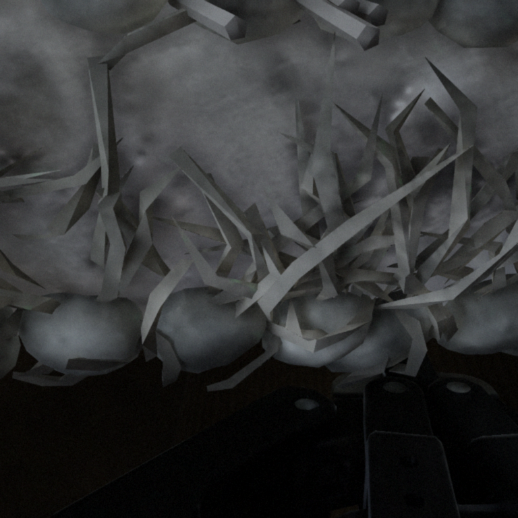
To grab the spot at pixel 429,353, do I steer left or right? right
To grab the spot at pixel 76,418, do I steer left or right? left
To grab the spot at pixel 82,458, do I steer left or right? left
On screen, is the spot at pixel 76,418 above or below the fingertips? below
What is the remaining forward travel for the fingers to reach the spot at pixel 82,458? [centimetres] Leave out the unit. 1
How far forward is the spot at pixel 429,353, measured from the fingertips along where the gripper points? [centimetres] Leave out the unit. 4
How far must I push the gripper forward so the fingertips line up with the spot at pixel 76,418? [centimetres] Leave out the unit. 2
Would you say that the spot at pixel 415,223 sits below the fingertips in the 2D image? no
